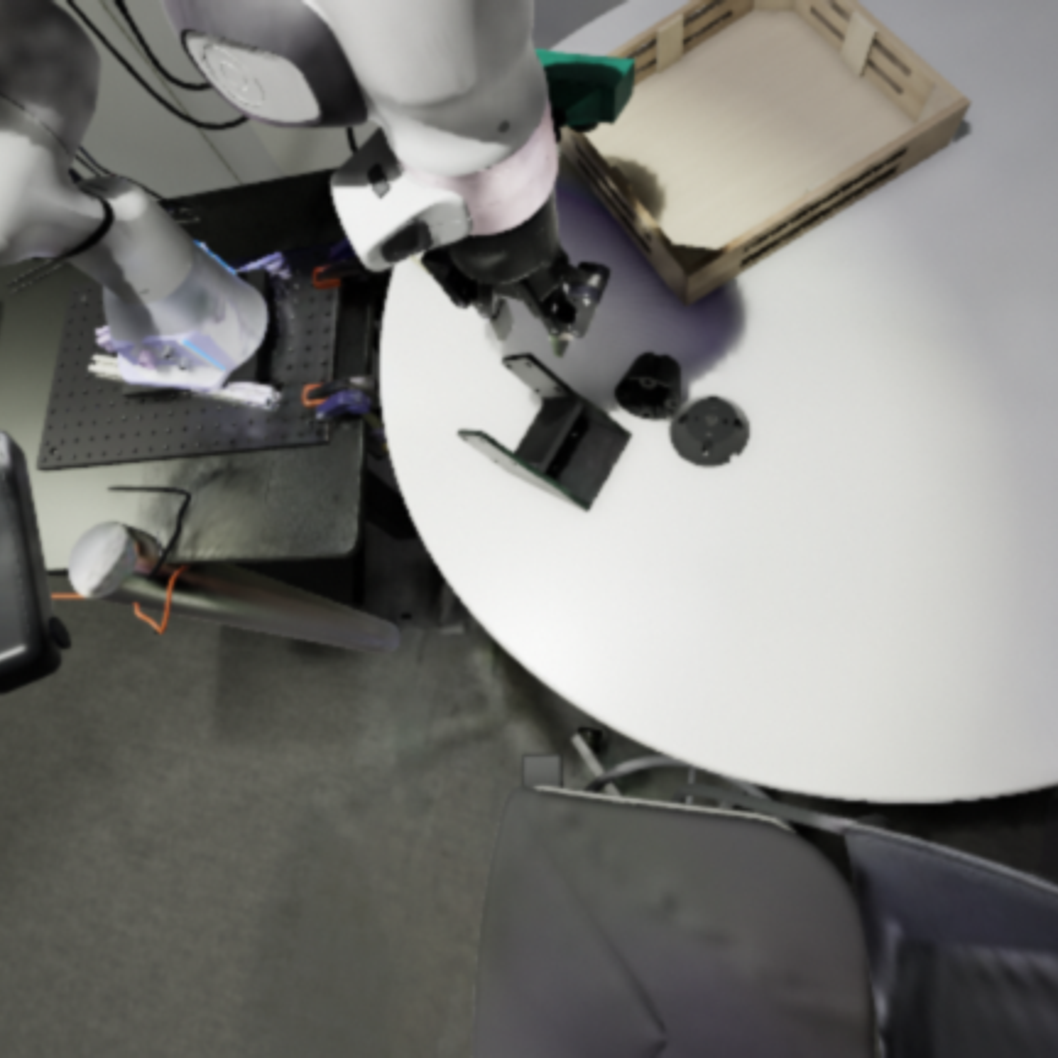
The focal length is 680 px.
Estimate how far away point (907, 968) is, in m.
0.542
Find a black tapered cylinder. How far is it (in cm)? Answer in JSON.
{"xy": [650, 400], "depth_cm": 65.8}
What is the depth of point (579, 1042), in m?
0.795
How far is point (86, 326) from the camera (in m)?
1.034
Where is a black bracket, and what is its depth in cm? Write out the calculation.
Location: (576, 476)
Endpoints: (519, 477), (572, 391)
Apparent size = √((572 - 519)² + (477 - 391)²) = 101 px
True size ≈ 9.5 cm
Depth = focal length · true size / apparent size = 680 · 9.5 / 101 = 64.0 cm
